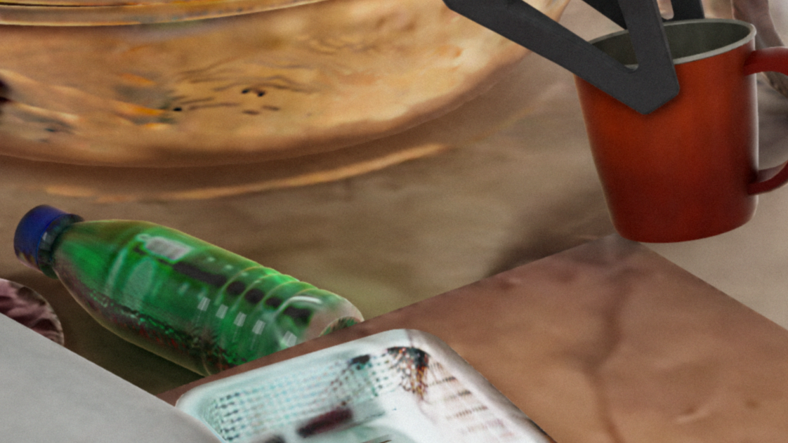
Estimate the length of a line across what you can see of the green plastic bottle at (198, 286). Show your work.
True size ≈ 5.2 cm
Endpoints: (169, 360), (216, 245)
Size in the image = √((216 - 169)² + (360 - 245)²) = 124 px
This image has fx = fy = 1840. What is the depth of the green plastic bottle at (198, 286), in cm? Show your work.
Depth = focal length × true size / size in the image = 1840 × 5.2 / 124 = 77.2 cm
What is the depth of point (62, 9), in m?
0.838
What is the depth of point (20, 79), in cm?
86.7
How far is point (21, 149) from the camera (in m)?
0.914
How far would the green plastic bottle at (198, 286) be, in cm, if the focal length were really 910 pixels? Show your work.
Depth = focal length × true size / size in the image = 910 × 5.2 / 124 = 38.2 cm
